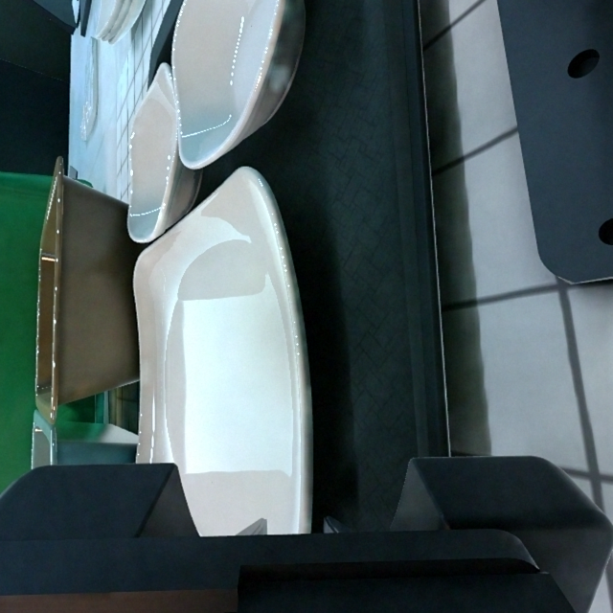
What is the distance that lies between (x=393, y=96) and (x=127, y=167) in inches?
18.72

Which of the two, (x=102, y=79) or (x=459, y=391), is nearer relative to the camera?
(x=459, y=391)

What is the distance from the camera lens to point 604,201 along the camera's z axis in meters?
0.08

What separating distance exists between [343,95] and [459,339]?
0.381ft

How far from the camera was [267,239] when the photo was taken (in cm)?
17.8

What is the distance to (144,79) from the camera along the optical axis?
443 mm

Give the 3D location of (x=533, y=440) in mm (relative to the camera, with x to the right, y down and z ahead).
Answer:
(63, 37, 99)

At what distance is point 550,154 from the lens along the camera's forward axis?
0.09 meters

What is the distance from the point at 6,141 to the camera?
1105mm

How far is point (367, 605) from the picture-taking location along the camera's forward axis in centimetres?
3.1

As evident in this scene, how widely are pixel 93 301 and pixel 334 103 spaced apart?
0.26 meters

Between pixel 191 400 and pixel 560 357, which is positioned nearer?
pixel 560 357

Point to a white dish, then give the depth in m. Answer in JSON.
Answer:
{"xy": [225, 89], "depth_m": 0.236}

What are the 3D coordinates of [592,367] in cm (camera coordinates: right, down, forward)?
(7.1, 1.5, 9.0)

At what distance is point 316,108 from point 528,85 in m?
0.10

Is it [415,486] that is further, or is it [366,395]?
[366,395]

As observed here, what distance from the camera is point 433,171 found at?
0.13 meters

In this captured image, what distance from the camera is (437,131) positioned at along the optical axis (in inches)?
4.96
